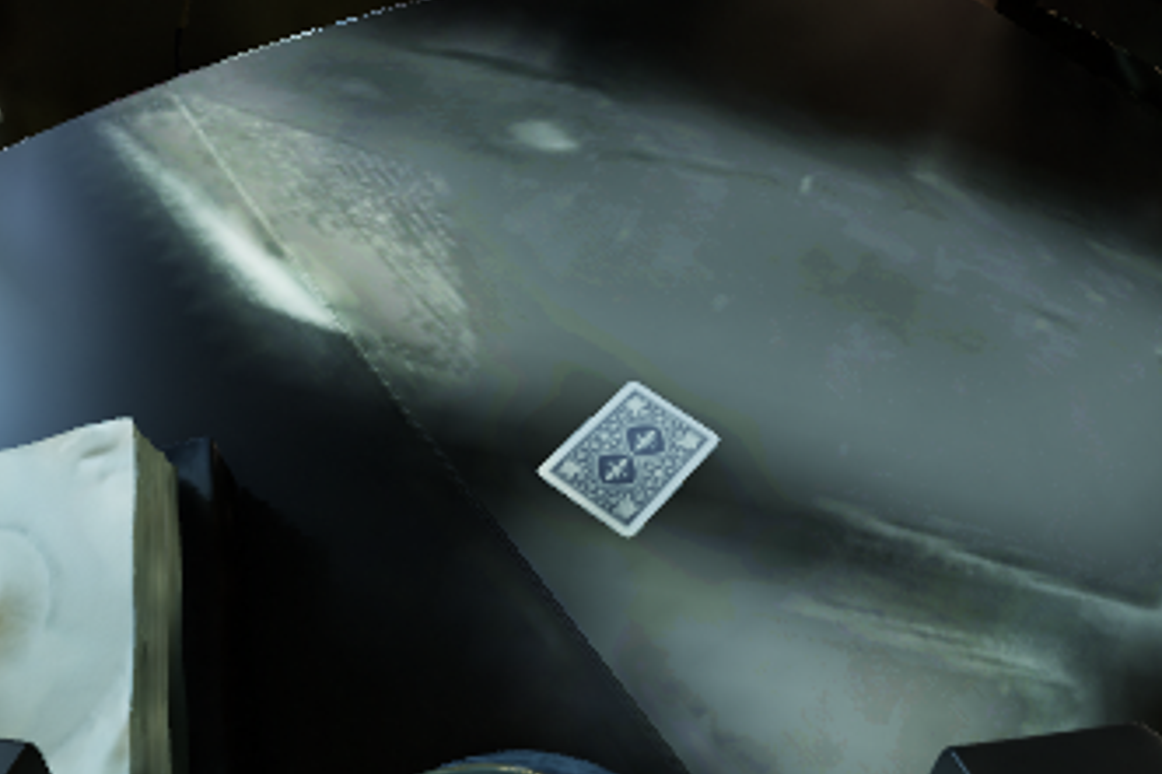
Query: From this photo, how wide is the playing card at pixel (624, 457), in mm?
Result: 62
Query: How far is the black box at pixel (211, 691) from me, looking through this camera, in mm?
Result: 368
